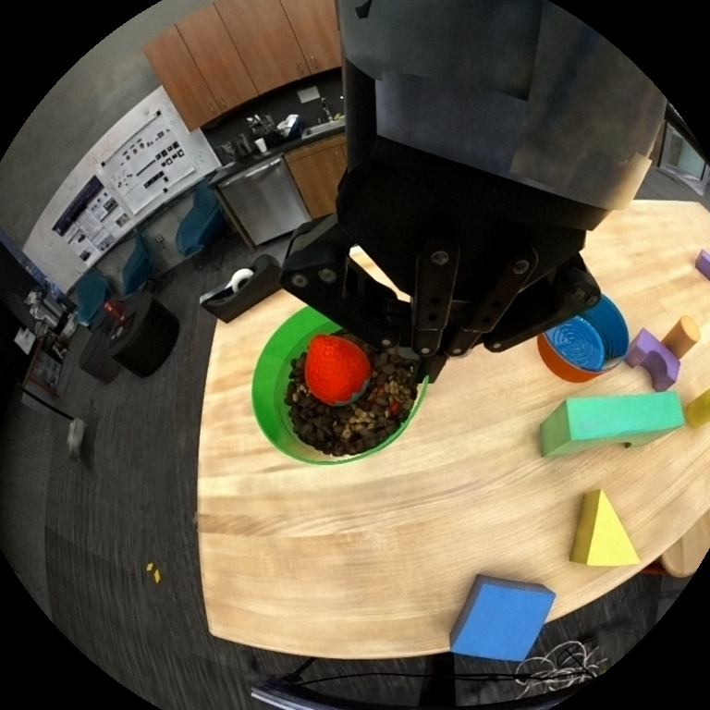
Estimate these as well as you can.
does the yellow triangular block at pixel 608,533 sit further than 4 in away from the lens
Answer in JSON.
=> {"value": true}
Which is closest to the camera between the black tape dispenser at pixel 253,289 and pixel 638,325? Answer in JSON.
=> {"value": "pixel 638,325"}
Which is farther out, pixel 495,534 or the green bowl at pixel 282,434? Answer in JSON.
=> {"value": "pixel 495,534"}
